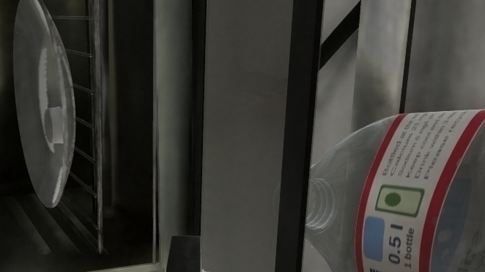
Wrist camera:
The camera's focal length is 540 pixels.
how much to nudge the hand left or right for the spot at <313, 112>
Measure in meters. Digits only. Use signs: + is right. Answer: 0.050
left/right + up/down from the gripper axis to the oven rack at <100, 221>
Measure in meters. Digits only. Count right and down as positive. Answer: (-0.067, 0.055)
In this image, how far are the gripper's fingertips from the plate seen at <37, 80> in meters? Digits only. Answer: 0.324
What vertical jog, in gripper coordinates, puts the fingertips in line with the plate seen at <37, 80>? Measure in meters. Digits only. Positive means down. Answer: -0.029
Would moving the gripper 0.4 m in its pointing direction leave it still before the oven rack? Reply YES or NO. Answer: NO.
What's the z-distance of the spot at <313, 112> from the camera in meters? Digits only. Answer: 0.212
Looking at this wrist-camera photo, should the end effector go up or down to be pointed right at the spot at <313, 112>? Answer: up
